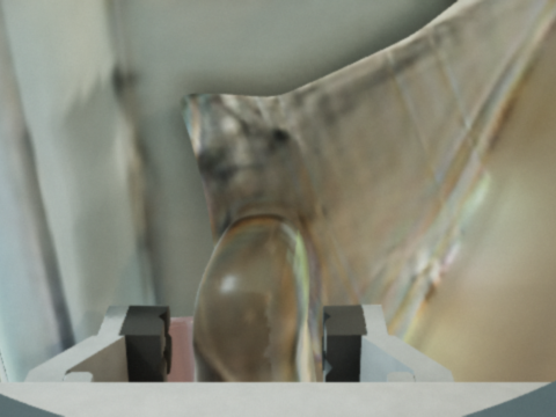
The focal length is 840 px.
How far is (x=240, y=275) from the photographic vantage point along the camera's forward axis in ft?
0.65

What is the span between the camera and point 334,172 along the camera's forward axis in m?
0.22

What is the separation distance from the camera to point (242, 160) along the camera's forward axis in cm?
23.0

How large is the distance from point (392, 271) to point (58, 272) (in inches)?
3.31

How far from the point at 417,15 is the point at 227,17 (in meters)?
0.05

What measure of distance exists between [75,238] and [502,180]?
10.6cm

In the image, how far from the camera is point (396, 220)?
0.708 ft

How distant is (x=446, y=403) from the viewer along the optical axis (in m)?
0.15

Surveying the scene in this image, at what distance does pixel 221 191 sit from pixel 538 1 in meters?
0.09

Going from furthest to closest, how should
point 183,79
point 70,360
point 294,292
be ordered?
point 183,79, point 294,292, point 70,360

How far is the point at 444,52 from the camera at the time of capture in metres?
0.20

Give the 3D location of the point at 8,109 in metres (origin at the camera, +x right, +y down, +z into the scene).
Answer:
(-0.053, -0.019, 0.166)

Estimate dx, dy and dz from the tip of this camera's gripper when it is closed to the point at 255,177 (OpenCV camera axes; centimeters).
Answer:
(0.2, -3.8, 1.4)

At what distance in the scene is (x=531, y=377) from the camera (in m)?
0.23

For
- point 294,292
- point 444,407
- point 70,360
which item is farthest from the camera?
point 294,292

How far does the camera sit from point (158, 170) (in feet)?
0.84

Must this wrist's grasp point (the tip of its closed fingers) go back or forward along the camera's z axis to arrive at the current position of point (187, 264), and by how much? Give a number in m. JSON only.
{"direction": "forward", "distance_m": 0.062}

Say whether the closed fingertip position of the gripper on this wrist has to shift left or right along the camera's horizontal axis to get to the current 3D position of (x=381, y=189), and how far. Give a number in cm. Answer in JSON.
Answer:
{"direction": "right", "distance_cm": 3.4}

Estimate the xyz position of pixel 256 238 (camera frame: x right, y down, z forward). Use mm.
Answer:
(-5, 7, 208)

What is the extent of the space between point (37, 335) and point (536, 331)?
128mm

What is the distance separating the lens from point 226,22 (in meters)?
0.23

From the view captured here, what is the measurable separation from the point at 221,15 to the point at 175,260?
0.286 feet

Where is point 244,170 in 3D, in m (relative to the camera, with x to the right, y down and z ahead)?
(-0.009, -0.010, 0.230)

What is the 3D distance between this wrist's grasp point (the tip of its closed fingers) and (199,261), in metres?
0.06

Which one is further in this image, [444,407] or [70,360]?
[70,360]

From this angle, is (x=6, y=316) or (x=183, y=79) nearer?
(x=6, y=316)

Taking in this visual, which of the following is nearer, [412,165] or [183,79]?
[412,165]
